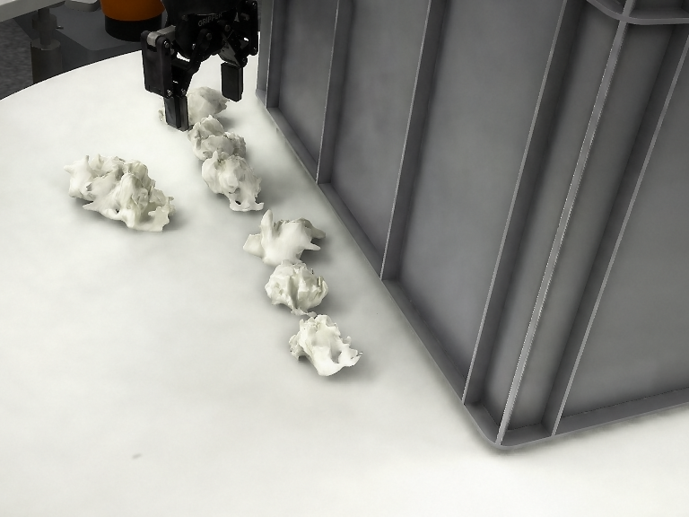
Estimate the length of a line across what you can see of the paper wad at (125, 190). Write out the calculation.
Actual size ≈ 10.5 cm
Edge pixels: (66, 165), (174, 211)
Size in the image = √((174 − 66)² + (211 − 165)²) = 117 px
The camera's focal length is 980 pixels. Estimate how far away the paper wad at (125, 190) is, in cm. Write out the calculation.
Depth = focal length × actual size / size in the image = 980 × 10.5 / 117 = 87.9 cm
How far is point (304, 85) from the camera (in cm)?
102.4
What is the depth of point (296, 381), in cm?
77.3
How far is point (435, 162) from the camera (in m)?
0.786
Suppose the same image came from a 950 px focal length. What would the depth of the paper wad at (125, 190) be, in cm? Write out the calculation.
Depth = focal length × actual size / size in the image = 950 × 10.5 / 117 = 85.3 cm
